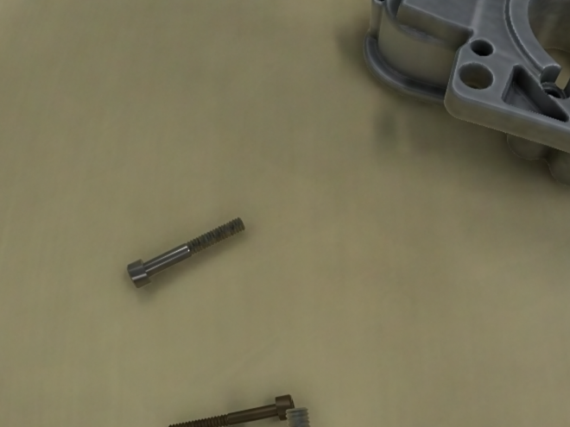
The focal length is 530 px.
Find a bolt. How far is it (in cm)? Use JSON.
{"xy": [176, 256], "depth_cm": 16.1}
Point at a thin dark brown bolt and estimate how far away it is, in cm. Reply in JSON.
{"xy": [263, 411], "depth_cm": 14.4}
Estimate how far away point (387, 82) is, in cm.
18.5
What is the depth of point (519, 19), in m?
0.15
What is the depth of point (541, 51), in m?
0.15
